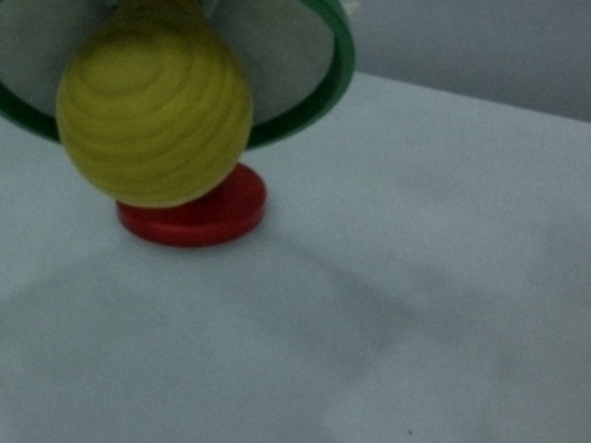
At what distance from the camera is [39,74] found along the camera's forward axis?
99 mm

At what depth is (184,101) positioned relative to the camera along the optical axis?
0.075m

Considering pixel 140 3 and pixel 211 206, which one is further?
pixel 211 206

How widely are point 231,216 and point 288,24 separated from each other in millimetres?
169

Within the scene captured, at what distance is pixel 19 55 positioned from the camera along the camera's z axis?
0.091m

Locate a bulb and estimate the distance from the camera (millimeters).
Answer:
(141, 129), 74 millimeters

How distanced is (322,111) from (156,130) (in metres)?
0.045

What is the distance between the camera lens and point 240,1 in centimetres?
10.3

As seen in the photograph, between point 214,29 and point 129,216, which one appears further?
point 129,216

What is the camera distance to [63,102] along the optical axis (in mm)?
77

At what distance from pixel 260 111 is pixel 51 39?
5.3 cm

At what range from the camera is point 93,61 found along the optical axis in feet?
0.242

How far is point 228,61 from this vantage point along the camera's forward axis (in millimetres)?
82

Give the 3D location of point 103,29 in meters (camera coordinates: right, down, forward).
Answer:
(-0.033, -0.033, 0.078)

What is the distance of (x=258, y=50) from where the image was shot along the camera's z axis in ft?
0.364

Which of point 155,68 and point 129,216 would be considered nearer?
point 155,68

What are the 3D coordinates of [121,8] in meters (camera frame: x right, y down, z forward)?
(-0.033, -0.041, 0.086)
